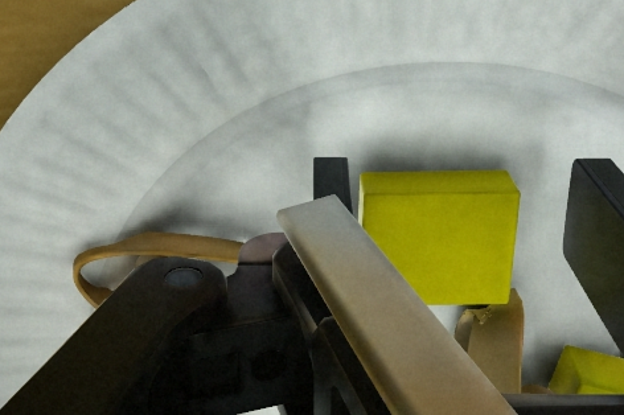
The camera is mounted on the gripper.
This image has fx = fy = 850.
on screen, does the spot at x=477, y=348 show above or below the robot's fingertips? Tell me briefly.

In the shot, the spot at x=477, y=348 is below the robot's fingertips.

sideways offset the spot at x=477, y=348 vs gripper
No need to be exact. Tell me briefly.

Best guess: 1 cm to the right.

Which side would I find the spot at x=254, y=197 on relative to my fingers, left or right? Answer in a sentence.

The answer is left.

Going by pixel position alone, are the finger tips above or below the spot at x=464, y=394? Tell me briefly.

In the photo, the finger tips are above the spot at x=464, y=394.

